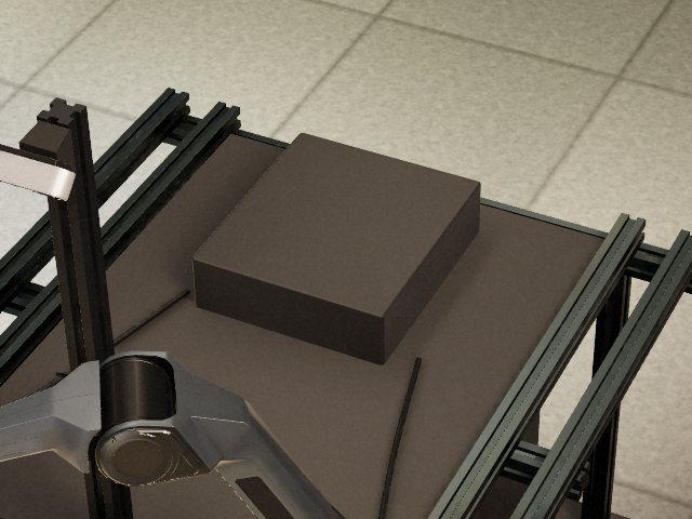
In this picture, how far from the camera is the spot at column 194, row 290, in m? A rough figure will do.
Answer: Approx. 2.3 meters.
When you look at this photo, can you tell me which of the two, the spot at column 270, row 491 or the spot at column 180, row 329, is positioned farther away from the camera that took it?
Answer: The spot at column 180, row 329.
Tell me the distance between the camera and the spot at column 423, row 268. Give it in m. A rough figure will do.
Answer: Approx. 2.3 meters.
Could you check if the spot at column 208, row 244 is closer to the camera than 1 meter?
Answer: No.
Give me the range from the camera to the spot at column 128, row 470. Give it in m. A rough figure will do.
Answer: Approx. 1.6 meters.
